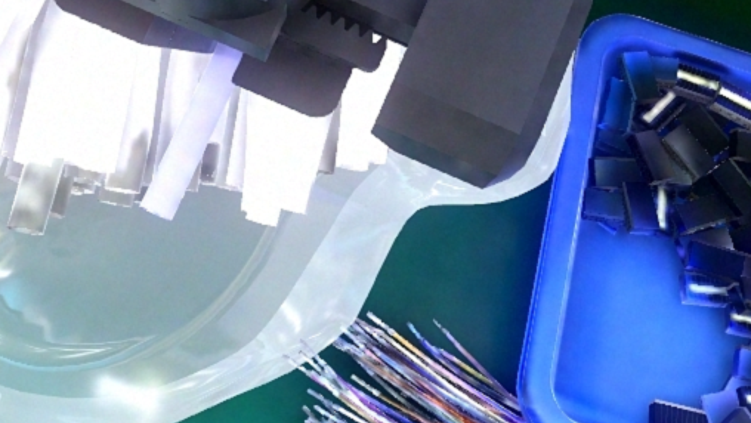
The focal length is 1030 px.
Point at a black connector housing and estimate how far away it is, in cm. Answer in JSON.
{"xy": [664, 156], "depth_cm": 41.3}
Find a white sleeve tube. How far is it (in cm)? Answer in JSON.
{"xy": [206, 104], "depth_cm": 33.8}
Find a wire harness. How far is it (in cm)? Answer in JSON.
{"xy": [345, 388], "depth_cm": 32.0}
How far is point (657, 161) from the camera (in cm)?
41.0
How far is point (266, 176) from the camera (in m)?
0.352
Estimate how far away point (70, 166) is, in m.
0.344
